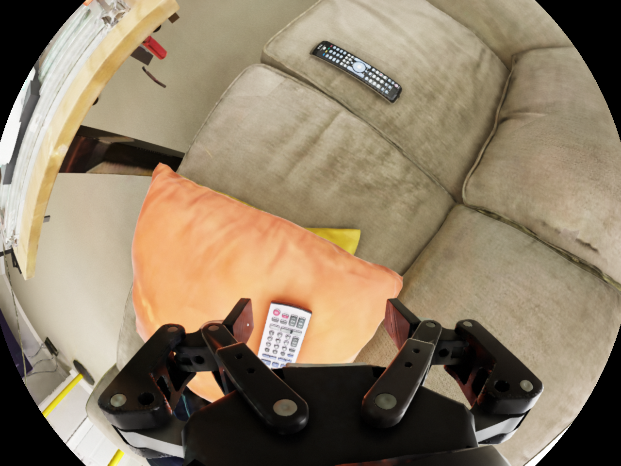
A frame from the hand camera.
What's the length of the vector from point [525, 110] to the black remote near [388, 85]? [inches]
Around 12.4 in.
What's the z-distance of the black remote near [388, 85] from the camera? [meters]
Around 0.364 m.
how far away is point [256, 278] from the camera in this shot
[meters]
Around 0.260 m.
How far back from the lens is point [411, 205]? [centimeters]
Around 43.3 cm.
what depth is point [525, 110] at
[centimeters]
Around 25.8 cm.
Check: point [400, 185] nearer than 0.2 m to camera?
No.
